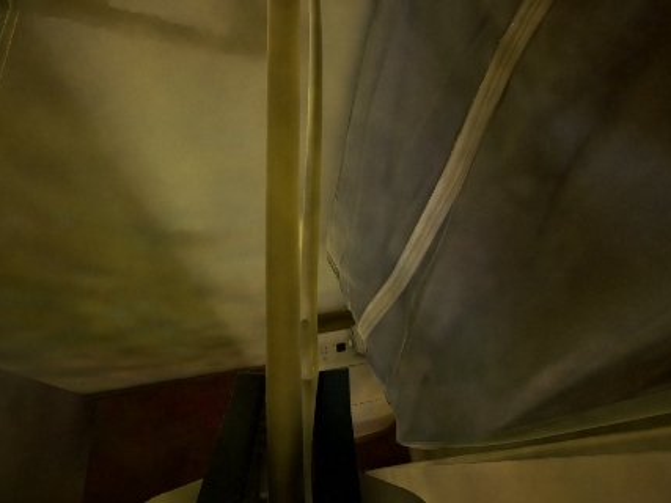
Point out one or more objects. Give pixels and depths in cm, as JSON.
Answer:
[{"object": "white hanger", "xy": [288, 447], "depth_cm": 6.3}]

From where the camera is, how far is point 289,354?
2.58 inches

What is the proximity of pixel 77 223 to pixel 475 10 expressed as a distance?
0.712 meters

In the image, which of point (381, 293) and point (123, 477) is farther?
point (123, 477)

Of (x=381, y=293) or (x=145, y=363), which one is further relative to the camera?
(x=145, y=363)

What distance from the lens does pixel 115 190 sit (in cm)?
62.0

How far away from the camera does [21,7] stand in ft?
1.245

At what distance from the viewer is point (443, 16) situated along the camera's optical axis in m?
0.325

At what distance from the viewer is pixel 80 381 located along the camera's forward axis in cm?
142.9

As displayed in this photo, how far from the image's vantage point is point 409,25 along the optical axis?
15.14 inches

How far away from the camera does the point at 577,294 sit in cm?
24.9

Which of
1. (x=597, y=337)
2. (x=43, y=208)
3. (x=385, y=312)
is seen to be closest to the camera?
(x=597, y=337)

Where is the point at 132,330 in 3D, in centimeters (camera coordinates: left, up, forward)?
(61.9, -24.3, 111.2)

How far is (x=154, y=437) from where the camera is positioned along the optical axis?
5.273 feet

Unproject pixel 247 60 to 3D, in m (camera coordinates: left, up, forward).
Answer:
(0.113, 0.245, 0.472)

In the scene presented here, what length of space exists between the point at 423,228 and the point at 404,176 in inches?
2.57

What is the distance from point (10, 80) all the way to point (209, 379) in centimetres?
151.5

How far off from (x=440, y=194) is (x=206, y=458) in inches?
65.09
